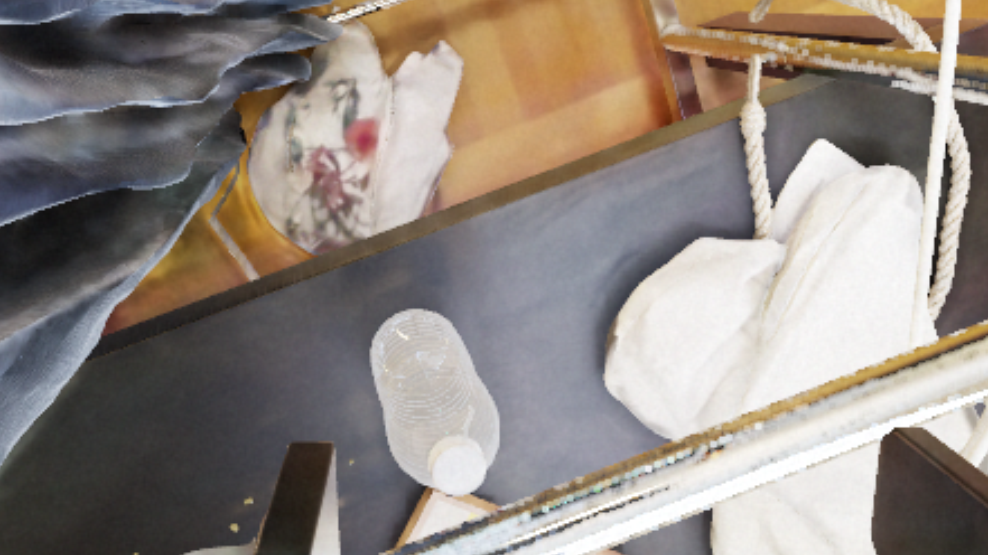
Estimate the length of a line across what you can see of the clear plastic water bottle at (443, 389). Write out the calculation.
True span ≈ 5.9 cm
Edges: (383, 413), (478, 376)
Span in pixels = sqrt((478 - 383)^2 + (413 - 376)^2) = 102 px
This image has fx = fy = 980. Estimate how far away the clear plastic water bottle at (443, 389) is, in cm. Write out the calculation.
Depth = focal length * true span / span in pixels = 980 * 5.9 / 102 = 56.7 cm
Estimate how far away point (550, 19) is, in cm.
110.8
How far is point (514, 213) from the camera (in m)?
0.682
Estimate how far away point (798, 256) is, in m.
0.681
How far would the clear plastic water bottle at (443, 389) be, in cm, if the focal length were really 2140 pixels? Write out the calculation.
Depth = focal length * true span / span in pixels = 2140 * 5.9 / 102 = 123.8 cm
